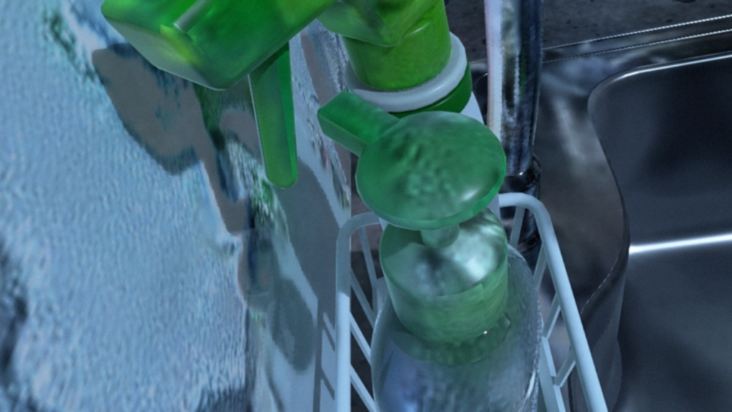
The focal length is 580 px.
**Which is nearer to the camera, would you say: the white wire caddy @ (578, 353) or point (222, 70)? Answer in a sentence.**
Out of the white wire caddy @ (578, 353) and point (222, 70), closest to the camera is point (222, 70).

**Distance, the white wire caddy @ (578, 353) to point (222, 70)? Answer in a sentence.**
The vector from the white wire caddy @ (578, 353) to point (222, 70) has a length of 6.9 inches.

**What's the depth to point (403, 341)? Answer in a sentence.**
From the viewpoint of this photo, point (403, 341) is 5.8 inches away.

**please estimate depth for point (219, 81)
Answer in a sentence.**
The distance between the camera and point (219, 81) comes out to 4.2 inches.

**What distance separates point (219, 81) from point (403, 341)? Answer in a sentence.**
The straight-line distance between point (219, 81) and point (403, 341) is 3.1 inches.

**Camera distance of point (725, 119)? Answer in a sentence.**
The distance from the camera to point (725, 119) is 18.5 inches.

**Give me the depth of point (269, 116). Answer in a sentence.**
Point (269, 116) sits 5.2 inches from the camera.

